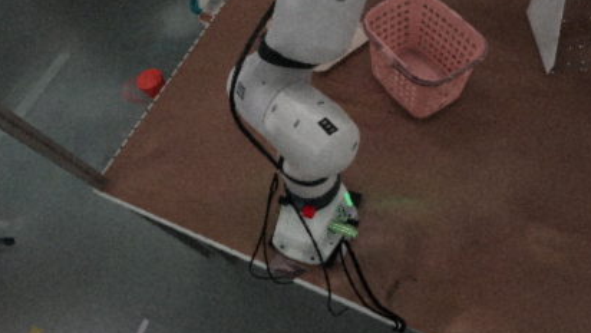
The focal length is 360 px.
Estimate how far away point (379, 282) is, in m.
0.799
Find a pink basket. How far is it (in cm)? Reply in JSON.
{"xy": [426, 92], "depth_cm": 83.4}
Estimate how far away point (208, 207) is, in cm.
94.5
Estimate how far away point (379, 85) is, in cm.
101.1
